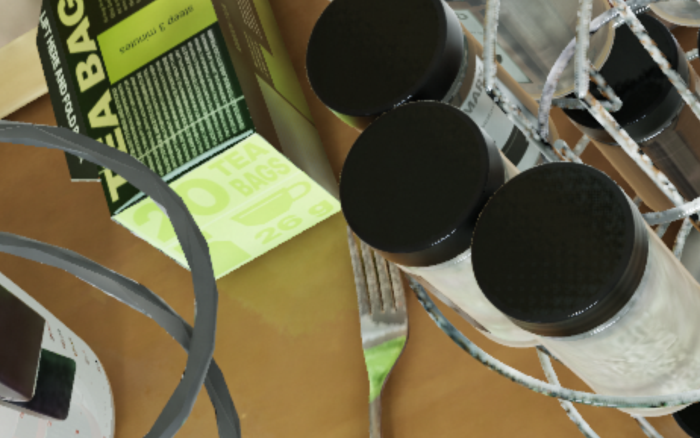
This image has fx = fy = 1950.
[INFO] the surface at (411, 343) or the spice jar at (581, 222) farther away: surface at (411, 343)
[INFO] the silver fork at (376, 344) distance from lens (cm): 79.0
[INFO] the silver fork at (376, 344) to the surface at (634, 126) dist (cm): 17.8
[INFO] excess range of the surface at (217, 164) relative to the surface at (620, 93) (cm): 10.7
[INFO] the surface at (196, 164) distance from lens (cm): 76.6
